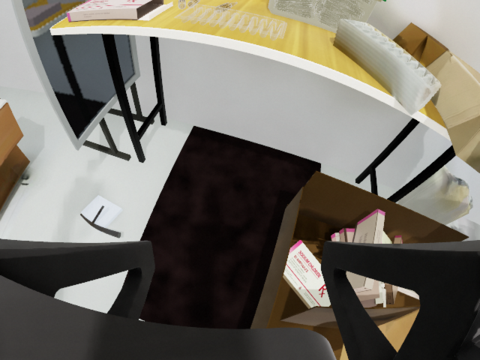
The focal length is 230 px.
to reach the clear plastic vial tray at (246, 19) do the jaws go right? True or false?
True
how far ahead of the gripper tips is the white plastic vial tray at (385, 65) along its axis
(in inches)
I'd say 10.0 in.
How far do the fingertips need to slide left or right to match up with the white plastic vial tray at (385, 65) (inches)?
Looks like 10.1 in to the right.
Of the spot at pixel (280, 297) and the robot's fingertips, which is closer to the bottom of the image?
The spot at pixel (280, 297) is closer to the bottom edge than the robot's fingertips.
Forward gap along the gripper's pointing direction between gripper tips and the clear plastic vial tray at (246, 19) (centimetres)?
The clear plastic vial tray at (246, 19): 31.9 cm.
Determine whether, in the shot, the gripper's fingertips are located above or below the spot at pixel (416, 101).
In the shot, the gripper's fingertips are below the spot at pixel (416, 101).
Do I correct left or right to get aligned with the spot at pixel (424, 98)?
Hmm, right.
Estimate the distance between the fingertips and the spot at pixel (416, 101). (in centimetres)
39.3 cm, roughly.
